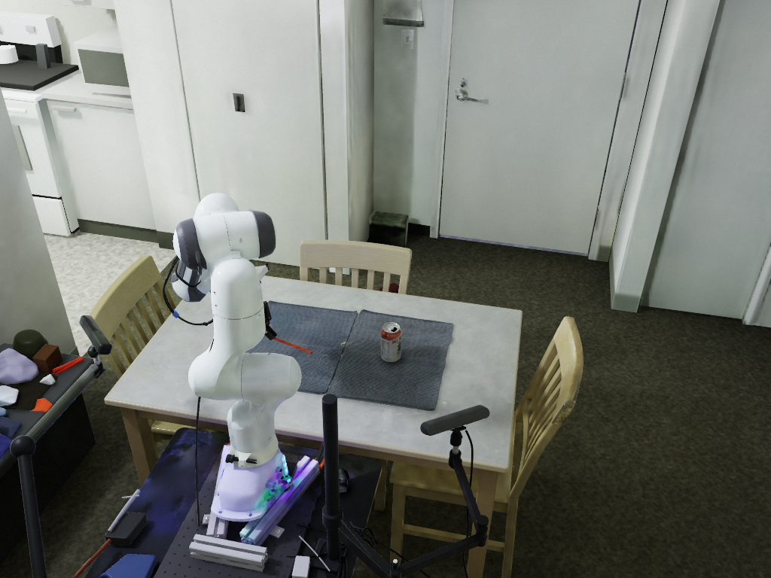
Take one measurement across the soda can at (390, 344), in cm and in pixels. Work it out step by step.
Real span ≈ 12.8 cm
Endpoints: (390, 322), (390, 362)
Span in the image = 362 - 322 = 40 px
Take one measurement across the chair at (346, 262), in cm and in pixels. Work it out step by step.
Real span ≈ 41.7 cm
Endpoints: (299, 256), (409, 271)
Span in the image = √((409 - 299)² + (271 - 256)²) = 111 px
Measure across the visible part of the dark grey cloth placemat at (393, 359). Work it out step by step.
Real span ≈ 33.1 cm
Endpoints: (343, 352), (444, 368)
Span in the image = √((444 - 343)² + (368 - 352)²) = 102 px
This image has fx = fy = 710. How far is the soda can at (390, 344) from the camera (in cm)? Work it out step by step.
Distance from the camera = focal length · real span / span in the image = 710 · 12.8 / 40 = 227.2 cm
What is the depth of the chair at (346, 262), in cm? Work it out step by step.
Distance from the camera = focal length · real span / span in the image = 710 · 41.7 / 111 = 266.7 cm
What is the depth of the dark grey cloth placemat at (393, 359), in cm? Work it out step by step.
Distance from the camera = focal length · real span / span in the image = 710 · 33.1 / 102 = 230.4 cm
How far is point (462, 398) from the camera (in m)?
2.15
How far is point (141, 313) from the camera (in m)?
2.49
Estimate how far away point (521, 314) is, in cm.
251.7
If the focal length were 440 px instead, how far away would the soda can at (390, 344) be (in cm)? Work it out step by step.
Distance from the camera = focal length · real span / span in the image = 440 · 12.8 / 40 = 140.8 cm
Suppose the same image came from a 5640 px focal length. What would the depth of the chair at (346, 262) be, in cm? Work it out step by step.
Distance from the camera = focal length · real span / span in the image = 5640 · 41.7 / 111 = 2118.8 cm
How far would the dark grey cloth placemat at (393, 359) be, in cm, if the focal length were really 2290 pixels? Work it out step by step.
Distance from the camera = focal length · real span / span in the image = 2290 · 33.1 / 102 = 743.1 cm
